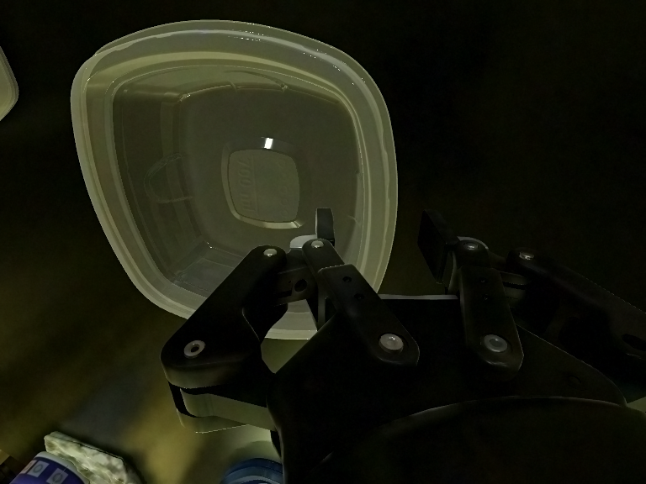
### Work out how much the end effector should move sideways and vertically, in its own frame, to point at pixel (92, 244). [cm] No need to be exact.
The in-plane displacement from the gripper axis to pixel (92, 244) amounts to 23 cm left and 7 cm down.

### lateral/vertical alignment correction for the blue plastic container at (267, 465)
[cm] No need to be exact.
The alignment correction needed for the blue plastic container at (267, 465) in the gripper's own frame is 10 cm left and 36 cm down.

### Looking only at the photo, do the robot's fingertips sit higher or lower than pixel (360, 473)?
In the photo, the robot's fingertips appear higher than pixel (360, 473).

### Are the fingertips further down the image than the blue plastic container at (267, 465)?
No.

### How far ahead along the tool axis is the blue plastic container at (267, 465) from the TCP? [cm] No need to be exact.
Looking down the gripper's axis, the fingertips are behind the blue plastic container at (267, 465) by 6 cm.

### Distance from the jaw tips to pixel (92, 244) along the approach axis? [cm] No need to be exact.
The remaining forward travel before the fingers are even with pixel (92, 244) is 10 cm.

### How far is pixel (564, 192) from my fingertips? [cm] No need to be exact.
The gap between the jaw tips and pixel (564, 192) is about 11 cm.

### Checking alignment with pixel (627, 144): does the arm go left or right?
With the gripper as reference, pixel (627, 144) sits to the right.

